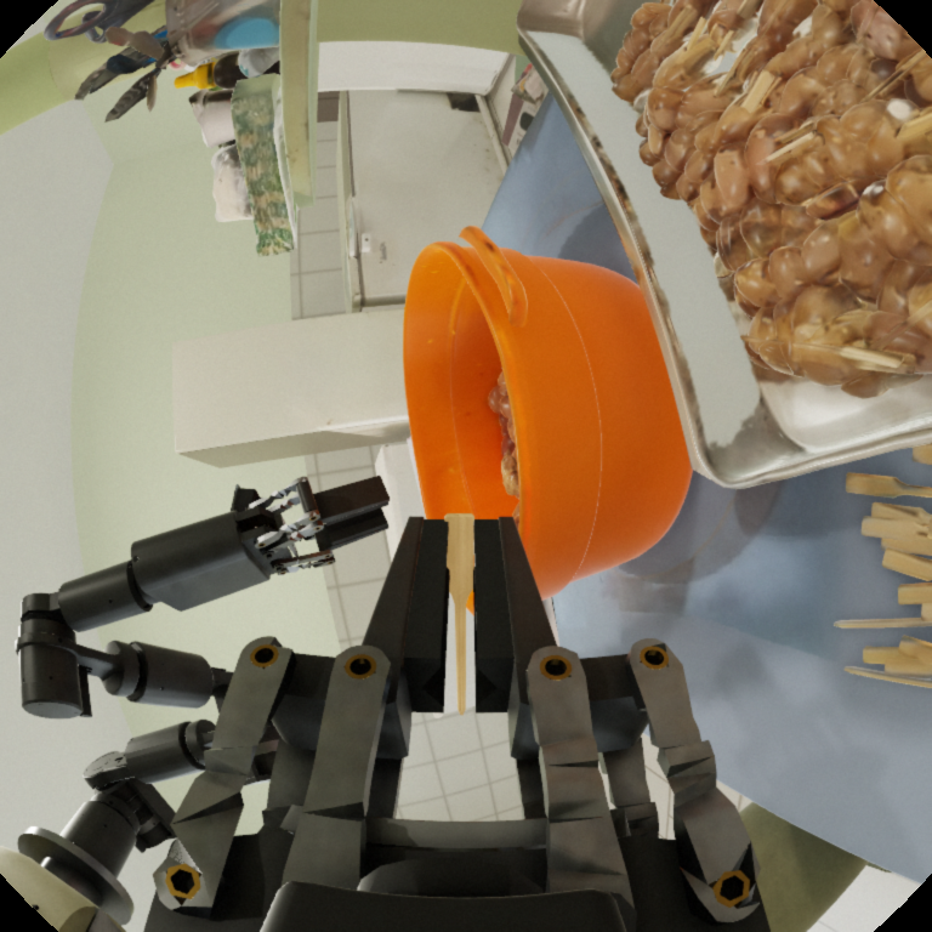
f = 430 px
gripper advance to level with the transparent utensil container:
18.4 centimeters
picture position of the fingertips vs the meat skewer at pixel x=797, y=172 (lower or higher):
Lower
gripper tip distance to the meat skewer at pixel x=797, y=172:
21.7 centimeters
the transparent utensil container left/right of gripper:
Left
